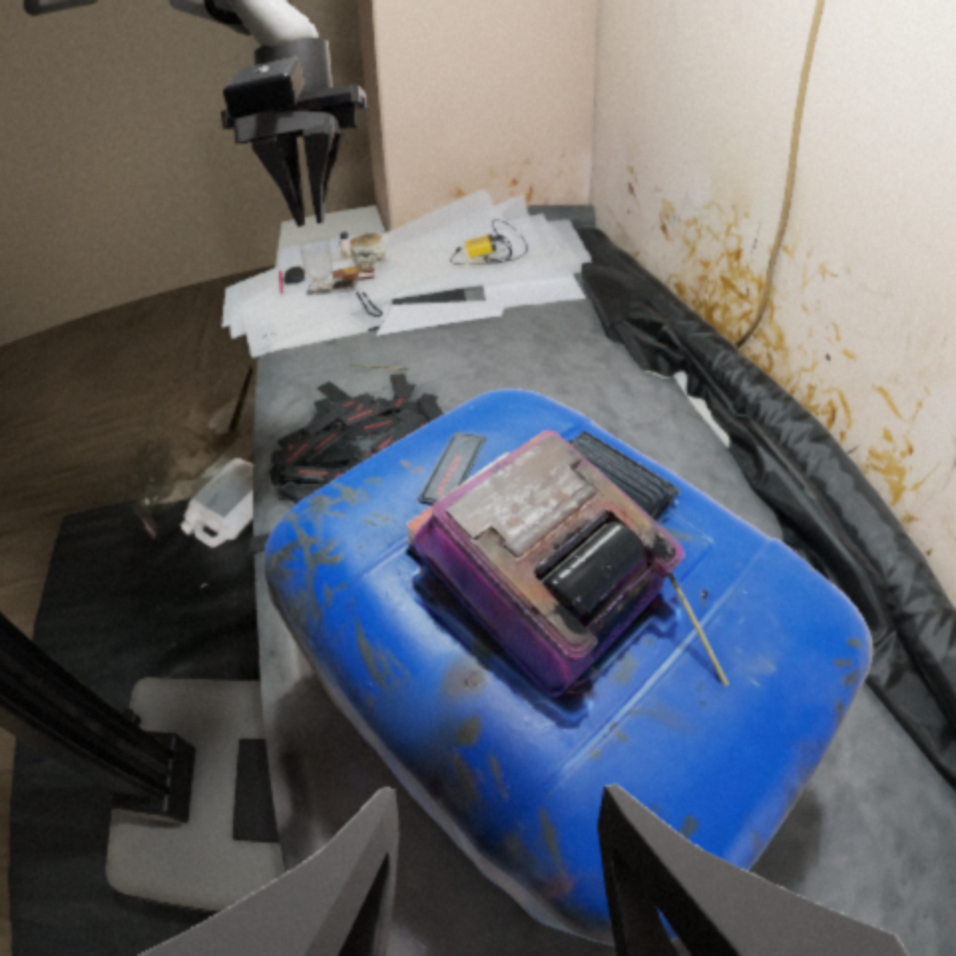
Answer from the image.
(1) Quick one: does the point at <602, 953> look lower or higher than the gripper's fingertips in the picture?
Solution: Lower
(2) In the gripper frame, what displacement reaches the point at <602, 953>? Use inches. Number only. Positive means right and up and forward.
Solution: (3.6, -12.8, 5.5)
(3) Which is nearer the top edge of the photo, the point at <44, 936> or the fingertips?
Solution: The fingertips
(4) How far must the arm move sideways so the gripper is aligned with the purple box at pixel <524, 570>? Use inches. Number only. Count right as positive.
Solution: 0.6
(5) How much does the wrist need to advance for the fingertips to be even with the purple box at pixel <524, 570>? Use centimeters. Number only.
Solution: 12.9
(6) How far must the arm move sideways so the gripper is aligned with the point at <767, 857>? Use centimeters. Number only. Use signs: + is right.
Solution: 24.1
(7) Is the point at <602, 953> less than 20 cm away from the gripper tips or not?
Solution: No
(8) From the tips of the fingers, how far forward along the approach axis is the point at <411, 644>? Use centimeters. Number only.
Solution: 14.8
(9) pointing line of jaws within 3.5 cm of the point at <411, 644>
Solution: No
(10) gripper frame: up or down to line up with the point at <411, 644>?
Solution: down
